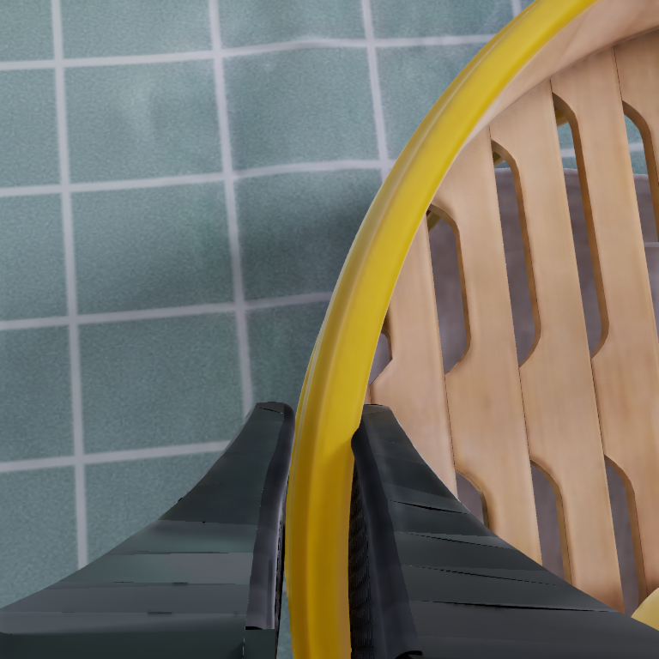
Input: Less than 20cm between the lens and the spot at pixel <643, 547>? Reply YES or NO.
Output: YES
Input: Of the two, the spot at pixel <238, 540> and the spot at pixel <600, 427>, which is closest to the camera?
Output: spot at pixel <238, 540>
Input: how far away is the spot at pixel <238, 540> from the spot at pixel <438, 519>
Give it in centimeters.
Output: 2.2
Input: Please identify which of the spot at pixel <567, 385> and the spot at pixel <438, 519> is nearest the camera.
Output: spot at pixel <438, 519>
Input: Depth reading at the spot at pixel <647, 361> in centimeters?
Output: 14.7
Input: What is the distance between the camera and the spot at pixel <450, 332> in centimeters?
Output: 21.4
